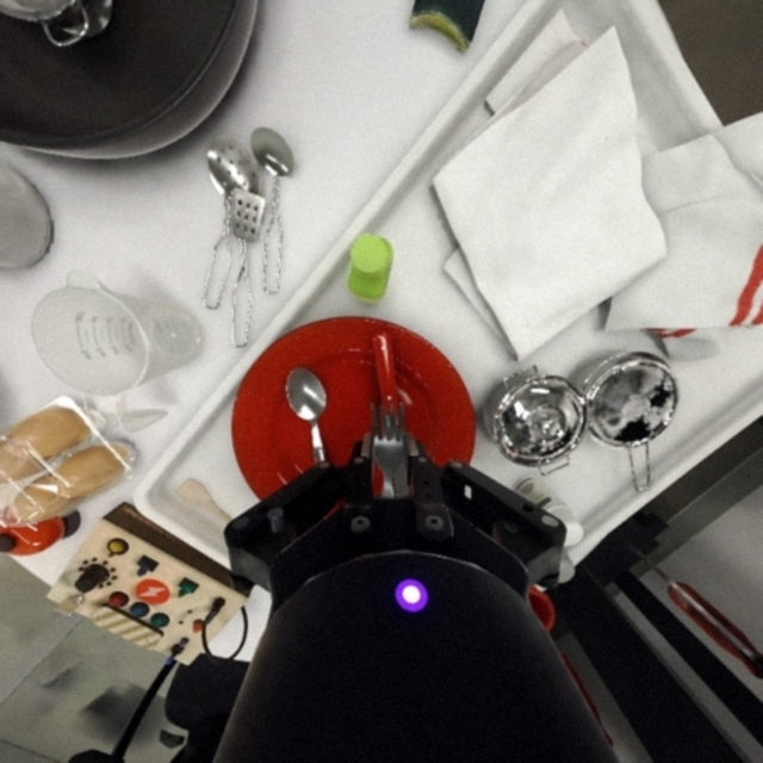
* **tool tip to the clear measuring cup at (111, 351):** 27 centimeters.
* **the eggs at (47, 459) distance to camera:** 23 centimeters.
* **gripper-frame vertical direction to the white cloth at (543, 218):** Up.
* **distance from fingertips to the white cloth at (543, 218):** 22 centimeters.
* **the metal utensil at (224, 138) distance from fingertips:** 28 centimeters.
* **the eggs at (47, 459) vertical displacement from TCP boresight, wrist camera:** 3 centimeters down.
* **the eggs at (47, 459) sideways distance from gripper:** 30 centimeters to the left.
